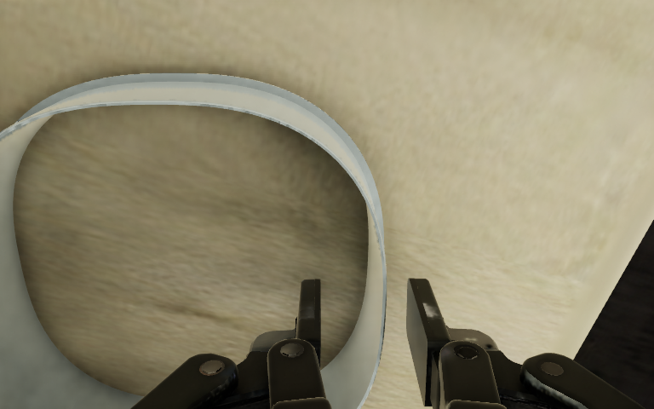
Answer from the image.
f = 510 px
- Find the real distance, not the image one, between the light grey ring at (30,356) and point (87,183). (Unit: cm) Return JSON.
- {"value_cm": 6.6}
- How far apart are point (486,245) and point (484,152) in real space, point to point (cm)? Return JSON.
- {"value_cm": 3.7}
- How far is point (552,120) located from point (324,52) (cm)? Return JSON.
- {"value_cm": 8.3}
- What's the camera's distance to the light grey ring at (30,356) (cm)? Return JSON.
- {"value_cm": 18.3}
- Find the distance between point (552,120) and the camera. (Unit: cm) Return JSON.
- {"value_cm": 17.8}
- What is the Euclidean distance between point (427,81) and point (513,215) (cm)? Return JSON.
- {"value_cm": 6.1}
